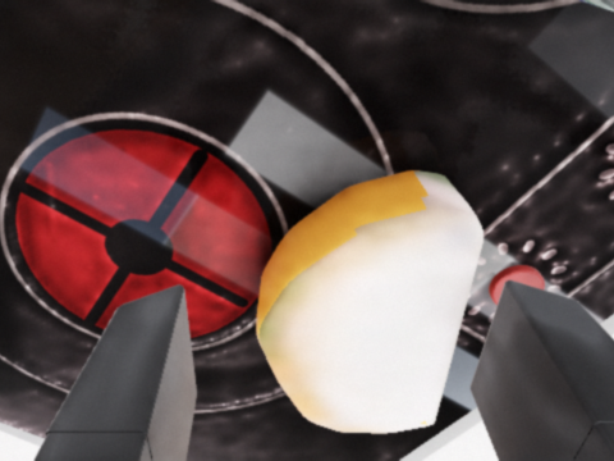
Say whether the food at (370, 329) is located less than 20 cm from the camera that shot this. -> Yes.
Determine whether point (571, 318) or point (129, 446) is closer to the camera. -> Point (129, 446).
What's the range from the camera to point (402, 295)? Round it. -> Approx. 9 cm.
